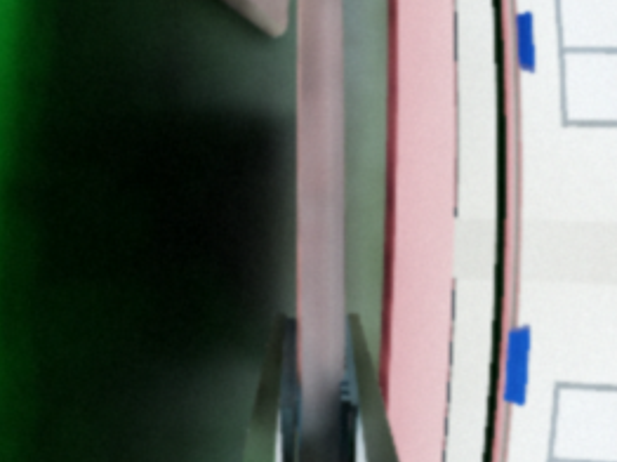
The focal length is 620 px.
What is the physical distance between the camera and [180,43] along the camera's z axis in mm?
306

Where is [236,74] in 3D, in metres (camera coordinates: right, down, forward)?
(-0.043, -0.094, 0.362)

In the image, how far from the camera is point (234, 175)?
1.186 ft

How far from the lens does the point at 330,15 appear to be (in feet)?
0.492

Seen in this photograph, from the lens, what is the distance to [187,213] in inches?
12.41

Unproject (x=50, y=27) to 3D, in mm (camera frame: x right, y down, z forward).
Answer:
(-100, -82, 221)

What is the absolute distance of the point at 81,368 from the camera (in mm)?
239

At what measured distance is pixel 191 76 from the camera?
0.317 meters

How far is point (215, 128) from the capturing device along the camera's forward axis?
0.341 meters

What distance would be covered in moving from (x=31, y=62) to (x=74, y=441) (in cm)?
15.2

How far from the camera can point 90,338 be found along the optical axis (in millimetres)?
245

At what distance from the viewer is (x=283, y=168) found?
427 mm

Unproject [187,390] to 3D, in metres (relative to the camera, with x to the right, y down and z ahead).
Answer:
(-0.064, 0.083, 0.313)
